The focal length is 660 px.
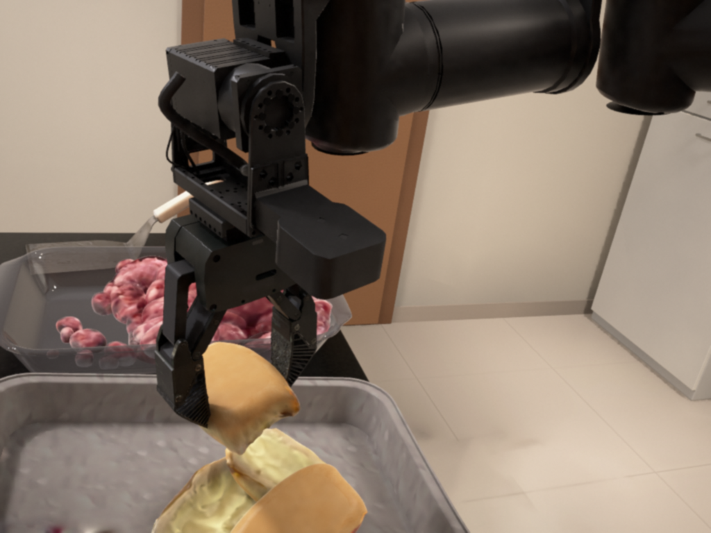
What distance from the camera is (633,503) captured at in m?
2.112

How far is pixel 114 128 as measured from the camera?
88.98 inches

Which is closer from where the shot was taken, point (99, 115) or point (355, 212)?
point (355, 212)

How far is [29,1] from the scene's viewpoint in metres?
2.023

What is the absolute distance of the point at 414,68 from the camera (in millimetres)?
430

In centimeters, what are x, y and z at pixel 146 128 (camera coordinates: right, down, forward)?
(-72.5, -47.7, 229.3)

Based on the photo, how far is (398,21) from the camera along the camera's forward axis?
0.415 metres

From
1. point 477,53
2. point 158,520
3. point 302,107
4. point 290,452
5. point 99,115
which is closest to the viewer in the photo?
point 302,107

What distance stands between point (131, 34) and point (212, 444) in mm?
1845

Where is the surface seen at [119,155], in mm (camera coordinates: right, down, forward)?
(-823, -388, 2303)

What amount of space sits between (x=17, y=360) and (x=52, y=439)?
0.516 feet

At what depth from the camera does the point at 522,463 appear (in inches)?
87.34

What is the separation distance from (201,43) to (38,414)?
1.438 ft

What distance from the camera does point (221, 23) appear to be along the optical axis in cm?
219.1

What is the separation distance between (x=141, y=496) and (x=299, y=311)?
24.8cm

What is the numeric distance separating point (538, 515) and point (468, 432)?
39.9 cm

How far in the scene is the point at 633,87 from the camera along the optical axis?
509 millimetres

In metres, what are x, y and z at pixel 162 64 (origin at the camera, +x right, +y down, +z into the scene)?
(-0.648, -0.678, 2.218)

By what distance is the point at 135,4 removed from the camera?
2116 millimetres

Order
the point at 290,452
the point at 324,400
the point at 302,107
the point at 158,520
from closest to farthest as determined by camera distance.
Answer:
the point at 302,107 < the point at 158,520 < the point at 290,452 < the point at 324,400

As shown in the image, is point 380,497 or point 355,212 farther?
point 380,497

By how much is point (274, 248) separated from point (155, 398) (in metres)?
0.320

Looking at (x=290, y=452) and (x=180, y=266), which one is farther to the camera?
(x=290, y=452)
